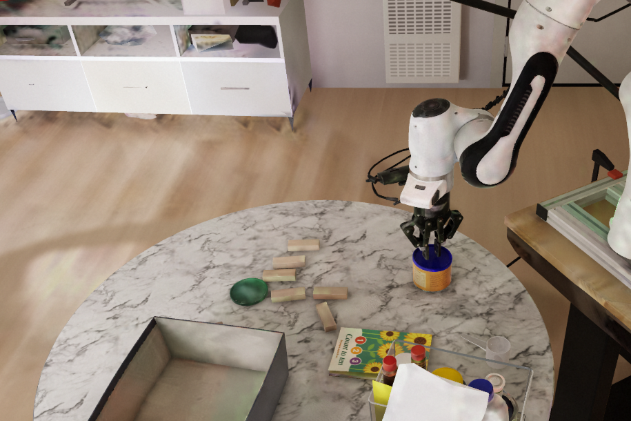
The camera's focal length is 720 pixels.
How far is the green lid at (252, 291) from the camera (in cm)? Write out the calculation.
Physical size ~ 8.8 cm
Endpoints: (229, 291), (268, 291)
Apparent size = 268 - 229 = 39 px
Distance = focal length * physical size / apparent size = 720 * 8.8 / 39 = 162.5 cm
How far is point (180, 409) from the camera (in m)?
1.364
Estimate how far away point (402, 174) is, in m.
1.473
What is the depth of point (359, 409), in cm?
133.7
